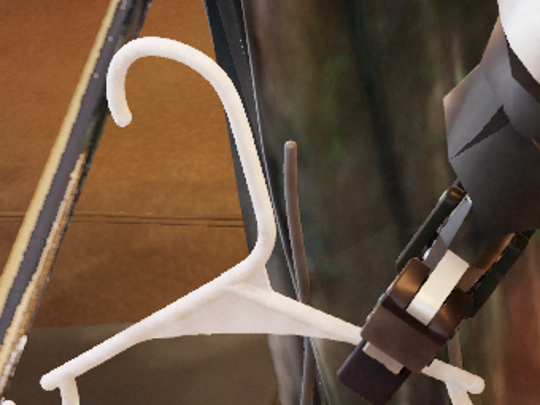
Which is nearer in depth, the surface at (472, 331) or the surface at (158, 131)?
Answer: the surface at (472, 331)
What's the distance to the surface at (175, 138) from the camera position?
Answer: 218 centimeters
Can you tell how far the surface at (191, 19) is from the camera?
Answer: 239 centimeters
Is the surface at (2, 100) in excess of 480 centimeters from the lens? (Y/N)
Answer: N
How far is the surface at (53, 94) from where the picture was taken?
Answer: 229 centimeters
